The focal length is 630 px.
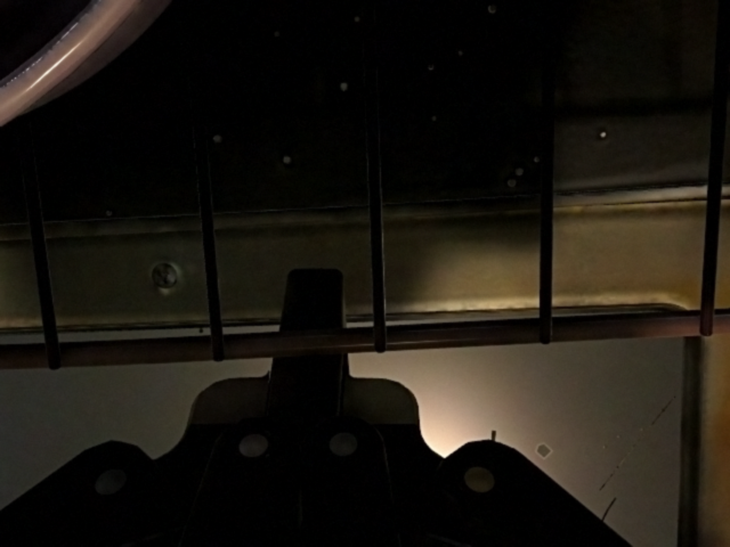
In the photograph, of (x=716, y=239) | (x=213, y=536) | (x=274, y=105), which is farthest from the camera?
(x=274, y=105)

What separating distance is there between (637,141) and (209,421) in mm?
131

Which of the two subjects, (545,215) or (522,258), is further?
(522,258)

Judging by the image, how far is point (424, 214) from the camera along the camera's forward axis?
170mm

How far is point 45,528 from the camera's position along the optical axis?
7.9 centimetres

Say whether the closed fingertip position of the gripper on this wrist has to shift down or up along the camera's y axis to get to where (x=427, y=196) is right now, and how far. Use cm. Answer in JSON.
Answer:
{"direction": "up", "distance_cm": 2.7}

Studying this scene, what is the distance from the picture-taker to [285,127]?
0.165m

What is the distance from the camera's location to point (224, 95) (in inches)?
6.47

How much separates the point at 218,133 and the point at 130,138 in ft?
0.074

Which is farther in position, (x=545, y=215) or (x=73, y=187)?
(x=73, y=187)

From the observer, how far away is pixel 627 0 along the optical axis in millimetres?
168

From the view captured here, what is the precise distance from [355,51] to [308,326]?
0.089 meters

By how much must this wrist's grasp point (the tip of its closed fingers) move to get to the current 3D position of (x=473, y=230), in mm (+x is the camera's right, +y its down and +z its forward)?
(39, -18, 40)

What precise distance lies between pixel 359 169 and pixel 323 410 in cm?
8.5

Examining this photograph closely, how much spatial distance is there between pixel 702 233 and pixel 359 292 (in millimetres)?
94

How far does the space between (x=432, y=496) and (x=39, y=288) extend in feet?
0.220

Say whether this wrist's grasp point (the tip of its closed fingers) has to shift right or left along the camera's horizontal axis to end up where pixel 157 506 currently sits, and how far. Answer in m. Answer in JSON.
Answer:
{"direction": "left", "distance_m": 0.019}

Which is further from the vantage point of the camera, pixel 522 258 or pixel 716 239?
pixel 522 258

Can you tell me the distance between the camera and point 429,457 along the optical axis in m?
0.093

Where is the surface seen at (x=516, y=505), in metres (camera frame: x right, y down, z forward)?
(0.019, 0.029, 0.081)

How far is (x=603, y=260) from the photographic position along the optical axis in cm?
17.3

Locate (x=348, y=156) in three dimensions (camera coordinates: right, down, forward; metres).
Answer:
(-0.004, -0.031, 0.166)

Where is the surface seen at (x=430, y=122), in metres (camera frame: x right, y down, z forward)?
(0.017, -0.039, 0.165)

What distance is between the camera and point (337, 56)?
0.167 m

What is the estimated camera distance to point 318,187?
16.7cm

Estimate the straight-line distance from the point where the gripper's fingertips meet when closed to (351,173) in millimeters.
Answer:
48

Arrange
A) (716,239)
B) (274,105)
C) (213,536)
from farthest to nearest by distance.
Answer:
(274,105), (716,239), (213,536)
